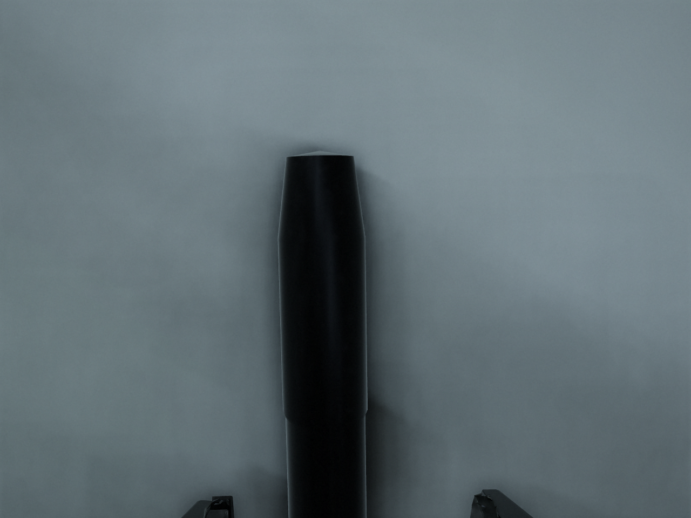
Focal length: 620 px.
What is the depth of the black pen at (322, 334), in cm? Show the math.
Actual span ≈ 1.3 cm
Edges: (280, 335), (366, 333)
Span in the image = √((366 − 280)² + (335 − 333)²) = 86 px
Distance from the camera = focal length × actual span / span in the image = 620 × 1.3 / 86 = 9.4 cm
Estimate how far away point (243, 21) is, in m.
0.100
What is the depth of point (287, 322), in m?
0.094
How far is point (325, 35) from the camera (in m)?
0.101
